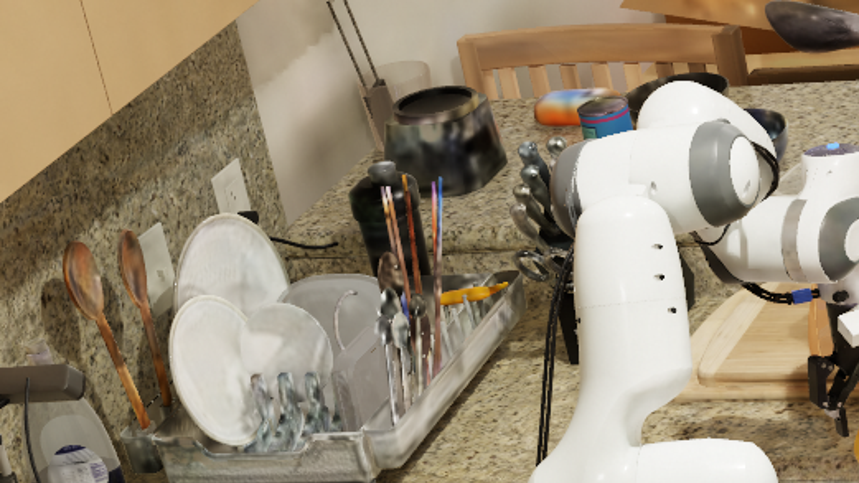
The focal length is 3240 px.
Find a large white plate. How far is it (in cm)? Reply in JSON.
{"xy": [215, 393], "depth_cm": 408.7}
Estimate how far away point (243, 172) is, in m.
4.474
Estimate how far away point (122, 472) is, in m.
3.998
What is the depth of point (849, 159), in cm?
363.3
